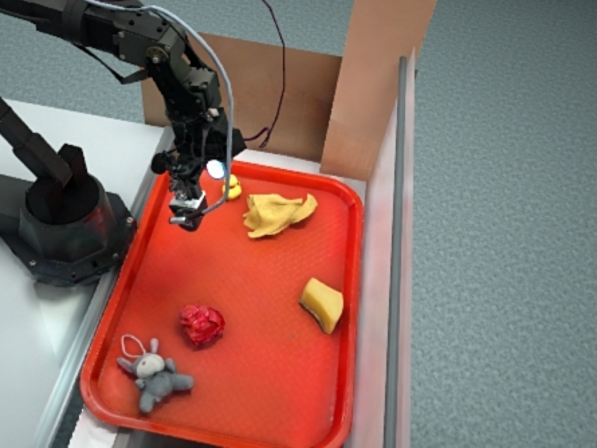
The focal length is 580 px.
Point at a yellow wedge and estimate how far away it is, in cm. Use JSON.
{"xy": [325, 311], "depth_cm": 70.2}
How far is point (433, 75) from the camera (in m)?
2.307
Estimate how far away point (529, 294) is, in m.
1.665
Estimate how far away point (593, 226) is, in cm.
185.1
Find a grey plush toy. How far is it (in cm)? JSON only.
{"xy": [158, 366], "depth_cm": 62.6}
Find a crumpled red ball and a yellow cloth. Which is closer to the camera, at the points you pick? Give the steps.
Crumpled red ball: pixel (197, 322), depth ≈ 66.8 cm
Yellow cloth: pixel (274, 216), depth ≈ 78.6 cm
Comparison: 66.8 < 78.6
Closer: crumpled red ball
